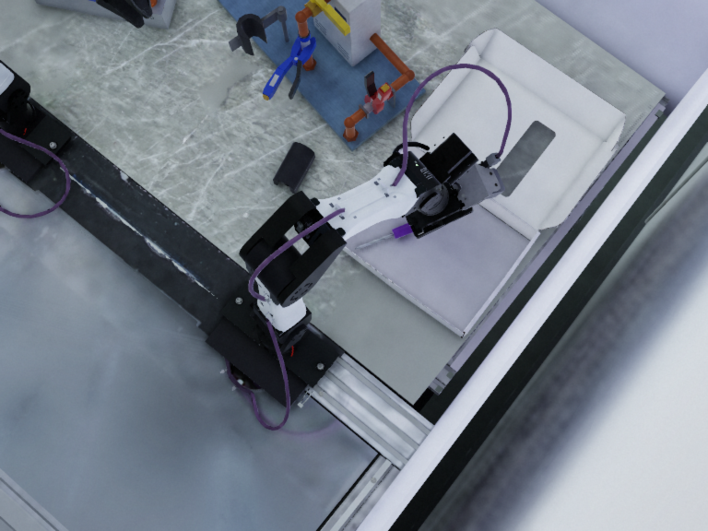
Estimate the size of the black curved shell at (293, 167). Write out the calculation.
Real size ≈ 7.8 cm
Endpoints: (285, 185), (306, 145)
Size in pixels = √((306 − 285)² + (185 − 145)²) = 45 px
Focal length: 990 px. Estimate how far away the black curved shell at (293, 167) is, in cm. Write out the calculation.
Depth = focal length × real size / size in pixels = 990 × 7.8 / 45 = 171.6 cm
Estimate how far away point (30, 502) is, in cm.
65.2
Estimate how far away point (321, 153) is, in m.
1.73
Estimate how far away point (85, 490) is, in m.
1.60
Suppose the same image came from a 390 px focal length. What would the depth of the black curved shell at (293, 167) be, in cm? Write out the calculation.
Depth = focal length × real size / size in pixels = 390 × 7.8 / 45 = 67.6 cm
